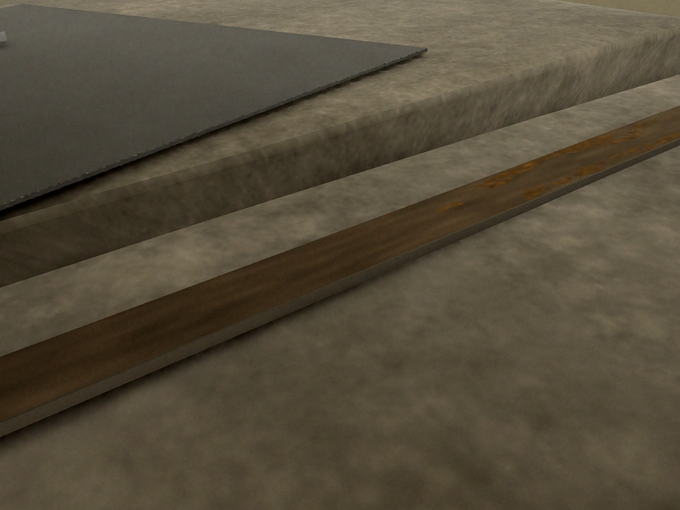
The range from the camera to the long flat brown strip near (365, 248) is 17.2 centimeters.
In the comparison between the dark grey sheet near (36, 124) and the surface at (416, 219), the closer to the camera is the surface at (416, 219).
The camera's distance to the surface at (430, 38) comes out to 36.4 centimeters.
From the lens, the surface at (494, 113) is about 31.2 centimeters away.
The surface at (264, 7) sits 47.6 centimeters from the camera.
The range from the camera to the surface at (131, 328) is 14.4 centimeters.
